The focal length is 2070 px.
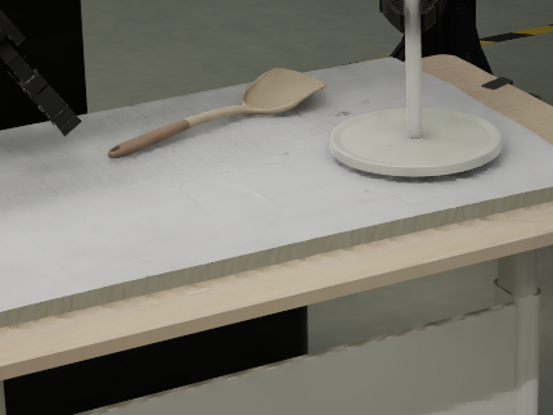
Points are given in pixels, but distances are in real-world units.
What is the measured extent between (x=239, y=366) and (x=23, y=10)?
57.8 cm

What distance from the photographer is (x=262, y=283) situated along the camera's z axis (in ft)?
7.340

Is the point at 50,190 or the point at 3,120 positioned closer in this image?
the point at 50,190

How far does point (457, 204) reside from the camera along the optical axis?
7.785ft

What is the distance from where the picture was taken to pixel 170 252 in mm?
2266

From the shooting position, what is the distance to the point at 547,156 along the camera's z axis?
8.235 ft

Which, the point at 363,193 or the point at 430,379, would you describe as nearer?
the point at 363,193

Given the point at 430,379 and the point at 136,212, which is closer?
the point at 136,212

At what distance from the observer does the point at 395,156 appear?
2.467 metres

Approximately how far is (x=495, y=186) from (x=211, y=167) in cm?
34.4

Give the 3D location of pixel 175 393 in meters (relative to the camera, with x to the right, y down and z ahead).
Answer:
(-0.117, 0.216, 2.394)

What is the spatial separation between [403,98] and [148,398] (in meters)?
0.580

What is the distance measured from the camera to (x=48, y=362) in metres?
2.095

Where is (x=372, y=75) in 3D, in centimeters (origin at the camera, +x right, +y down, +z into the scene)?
(12.9, -17.9, 279.5)

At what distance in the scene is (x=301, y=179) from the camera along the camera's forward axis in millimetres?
2455

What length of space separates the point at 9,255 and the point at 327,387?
1.475 ft

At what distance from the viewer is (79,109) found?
2966 mm
